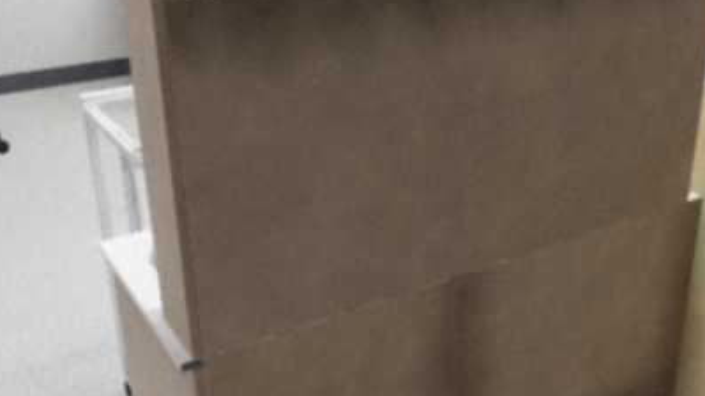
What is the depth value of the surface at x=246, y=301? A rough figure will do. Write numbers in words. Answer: Sixty-eight centimetres
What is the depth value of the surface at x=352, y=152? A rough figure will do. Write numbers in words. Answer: Sixty-nine centimetres
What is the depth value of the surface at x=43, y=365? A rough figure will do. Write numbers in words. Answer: One hundred eighty-six centimetres
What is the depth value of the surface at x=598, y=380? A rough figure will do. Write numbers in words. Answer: Ninety-eight centimetres
